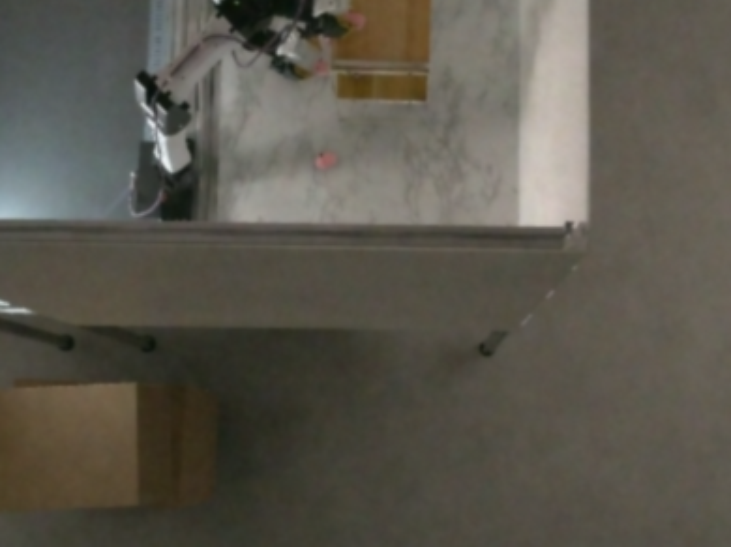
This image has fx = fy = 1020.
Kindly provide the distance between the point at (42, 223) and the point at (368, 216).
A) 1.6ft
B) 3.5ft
B
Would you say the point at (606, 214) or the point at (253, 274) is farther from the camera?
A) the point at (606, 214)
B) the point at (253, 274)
A
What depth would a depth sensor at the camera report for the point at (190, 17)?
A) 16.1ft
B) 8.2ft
B
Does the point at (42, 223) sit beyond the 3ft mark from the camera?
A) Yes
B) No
A
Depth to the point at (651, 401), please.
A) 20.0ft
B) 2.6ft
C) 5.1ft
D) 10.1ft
D
